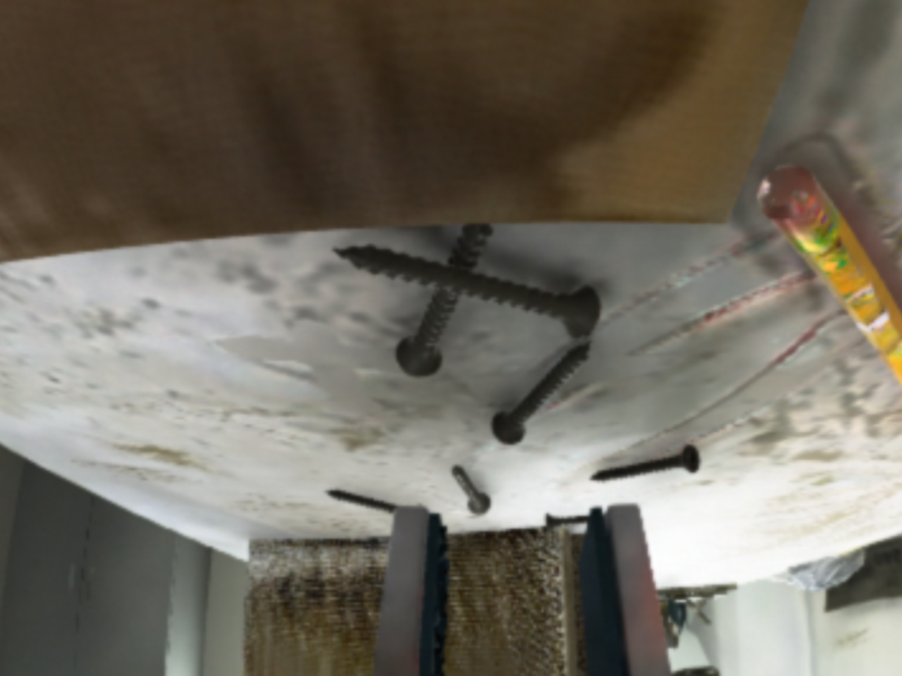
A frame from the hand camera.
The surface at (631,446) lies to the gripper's right.
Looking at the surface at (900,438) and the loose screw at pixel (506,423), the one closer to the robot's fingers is the loose screw at pixel (506,423).
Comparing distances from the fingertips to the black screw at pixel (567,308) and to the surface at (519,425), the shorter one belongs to the surface at (519,425).
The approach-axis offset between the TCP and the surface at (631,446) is 0.04 meters.
